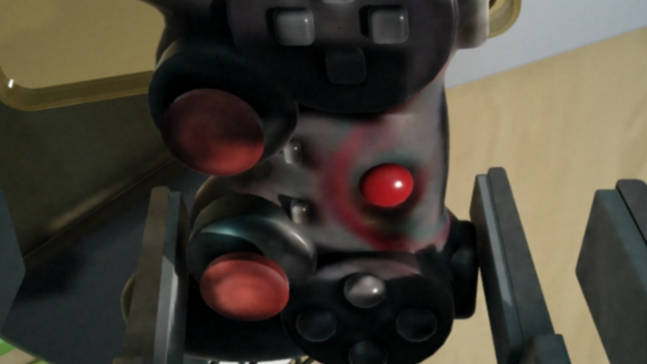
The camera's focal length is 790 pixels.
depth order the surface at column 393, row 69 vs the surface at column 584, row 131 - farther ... the surface at column 584, row 131
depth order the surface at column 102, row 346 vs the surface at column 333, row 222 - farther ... the surface at column 102, row 346
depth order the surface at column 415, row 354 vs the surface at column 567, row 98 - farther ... the surface at column 567, row 98
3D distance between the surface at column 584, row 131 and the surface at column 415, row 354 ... 198 mm
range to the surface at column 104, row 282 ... 312 mm
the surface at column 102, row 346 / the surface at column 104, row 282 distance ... 42 mm
